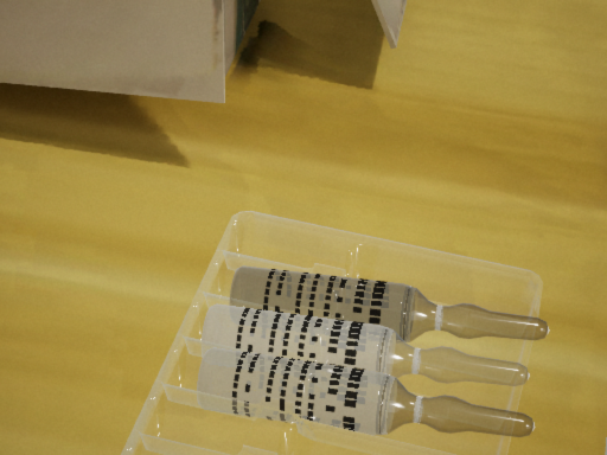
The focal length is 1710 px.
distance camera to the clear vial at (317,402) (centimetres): 46.8
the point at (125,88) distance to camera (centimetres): 55.7
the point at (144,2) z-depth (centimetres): 55.1
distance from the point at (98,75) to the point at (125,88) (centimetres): 1.0
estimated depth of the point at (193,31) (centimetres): 55.0
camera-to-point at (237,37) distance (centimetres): 62.5
